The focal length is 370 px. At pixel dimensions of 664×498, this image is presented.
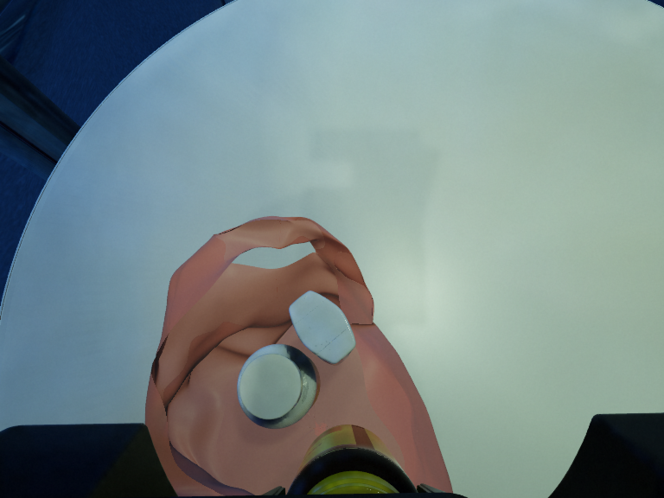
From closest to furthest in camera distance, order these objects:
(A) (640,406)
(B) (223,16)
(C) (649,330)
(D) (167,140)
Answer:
(A) (640,406)
(C) (649,330)
(D) (167,140)
(B) (223,16)

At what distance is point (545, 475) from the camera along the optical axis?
30.0 cm

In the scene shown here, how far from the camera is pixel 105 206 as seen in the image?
0.389 meters

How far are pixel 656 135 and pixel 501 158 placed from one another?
17.8cm

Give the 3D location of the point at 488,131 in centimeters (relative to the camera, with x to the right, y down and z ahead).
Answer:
(17.5, -13.1, 41.2)

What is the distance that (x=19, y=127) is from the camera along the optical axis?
899mm

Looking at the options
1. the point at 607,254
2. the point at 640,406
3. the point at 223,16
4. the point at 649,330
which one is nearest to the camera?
the point at 640,406

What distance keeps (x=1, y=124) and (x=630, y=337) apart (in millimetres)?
1286

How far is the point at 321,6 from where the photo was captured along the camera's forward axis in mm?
481

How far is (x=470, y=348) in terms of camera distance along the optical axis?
0.334 meters

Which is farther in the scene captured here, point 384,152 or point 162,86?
point 162,86

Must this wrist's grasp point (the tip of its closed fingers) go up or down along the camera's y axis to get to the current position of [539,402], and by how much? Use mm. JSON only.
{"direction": "down", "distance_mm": 40}

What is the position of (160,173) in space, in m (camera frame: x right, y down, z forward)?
(-0.187, -0.083, 0.401)

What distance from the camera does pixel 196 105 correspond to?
0.431 m

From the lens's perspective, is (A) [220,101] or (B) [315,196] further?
(A) [220,101]

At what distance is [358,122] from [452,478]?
35.9 centimetres

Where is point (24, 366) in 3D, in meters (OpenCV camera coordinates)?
(-0.281, 0.107, 0.336)

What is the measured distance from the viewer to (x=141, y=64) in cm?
45.3

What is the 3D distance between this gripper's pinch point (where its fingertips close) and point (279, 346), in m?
0.133

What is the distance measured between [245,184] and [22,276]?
0.238 m

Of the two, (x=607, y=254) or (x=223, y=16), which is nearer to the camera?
(x=607, y=254)

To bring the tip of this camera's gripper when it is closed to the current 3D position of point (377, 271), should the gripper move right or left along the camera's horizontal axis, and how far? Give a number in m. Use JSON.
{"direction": "right", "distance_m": 0.038}

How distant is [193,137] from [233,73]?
0.325 feet

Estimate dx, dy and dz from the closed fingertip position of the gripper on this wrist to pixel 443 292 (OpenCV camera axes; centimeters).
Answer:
(10.0, -5.1, 21.4)

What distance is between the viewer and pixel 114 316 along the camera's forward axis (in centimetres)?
35.0

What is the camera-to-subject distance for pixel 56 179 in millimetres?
401

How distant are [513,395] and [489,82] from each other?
1.134ft
